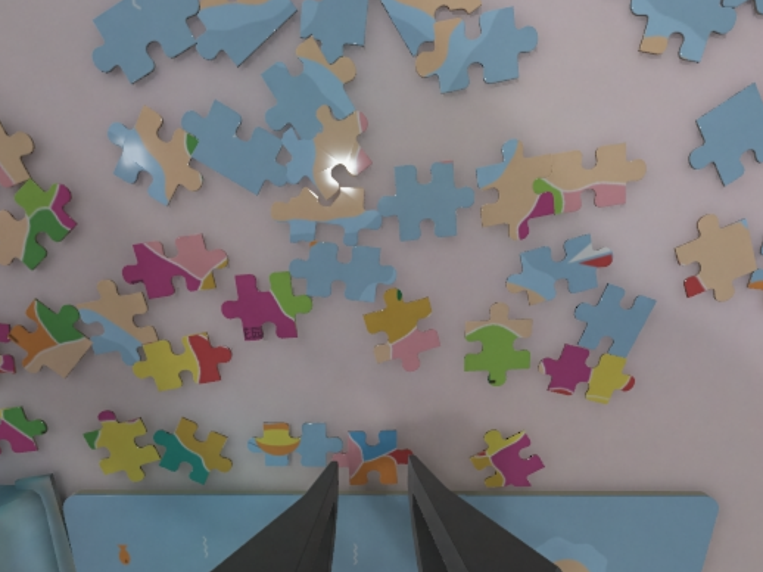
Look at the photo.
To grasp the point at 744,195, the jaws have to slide right.
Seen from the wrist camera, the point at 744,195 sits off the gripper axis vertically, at one hundred twelve millimetres up.
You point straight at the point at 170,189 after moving seventy-six millimetres to the left and one hundred fourteen millimetres up.
